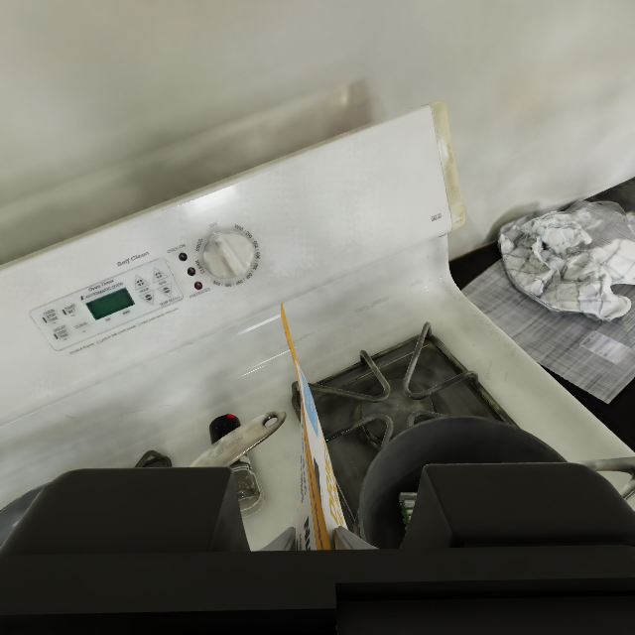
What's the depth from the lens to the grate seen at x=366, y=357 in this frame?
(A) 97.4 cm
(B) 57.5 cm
B
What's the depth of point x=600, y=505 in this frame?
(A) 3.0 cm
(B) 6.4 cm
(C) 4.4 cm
C
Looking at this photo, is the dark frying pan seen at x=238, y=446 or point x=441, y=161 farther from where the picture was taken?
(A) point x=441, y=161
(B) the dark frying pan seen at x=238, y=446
A
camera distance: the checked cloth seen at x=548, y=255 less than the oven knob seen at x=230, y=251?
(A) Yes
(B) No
B
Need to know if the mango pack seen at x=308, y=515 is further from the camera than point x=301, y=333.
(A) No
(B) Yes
A
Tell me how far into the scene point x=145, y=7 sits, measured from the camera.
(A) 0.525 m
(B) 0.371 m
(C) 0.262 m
A
